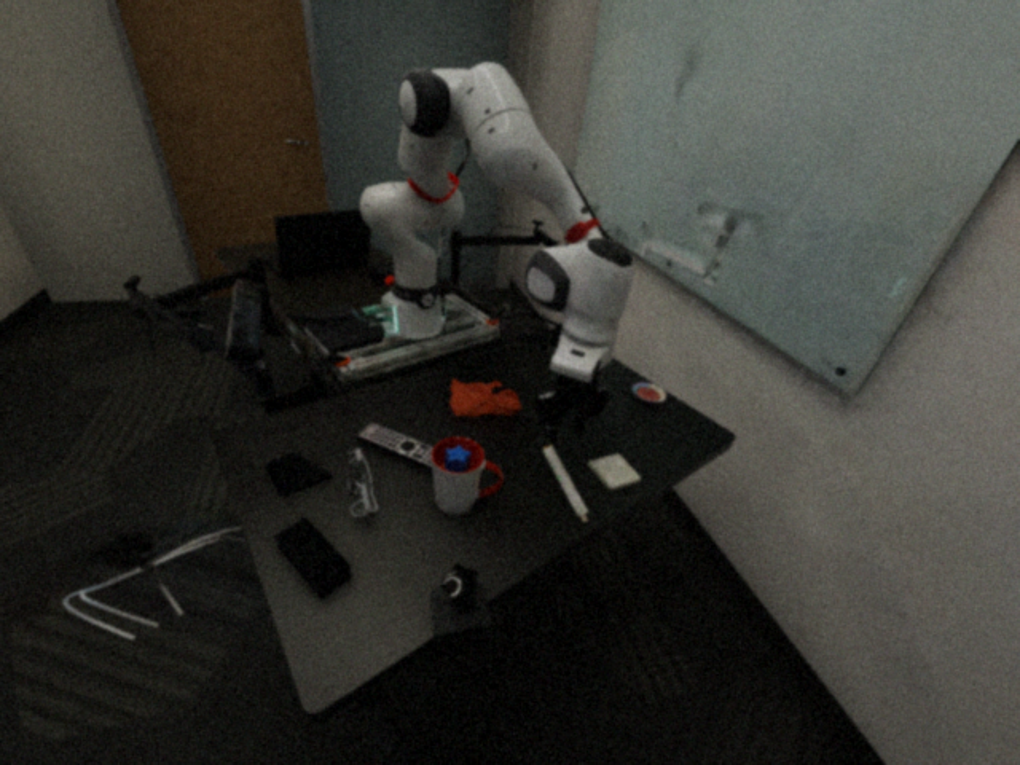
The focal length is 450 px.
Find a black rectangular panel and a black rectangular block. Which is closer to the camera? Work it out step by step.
Black rectangular panel: pixel (314, 255), depth ~ 165.2 cm
Black rectangular block: pixel (309, 558), depth ~ 66.8 cm
Comparison: 66.8 < 165.2
Answer: black rectangular block
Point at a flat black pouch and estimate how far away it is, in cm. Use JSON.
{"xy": [300, 472], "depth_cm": 82.3}
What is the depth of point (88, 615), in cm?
138.6
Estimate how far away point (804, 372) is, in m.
1.287
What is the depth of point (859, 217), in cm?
107.5
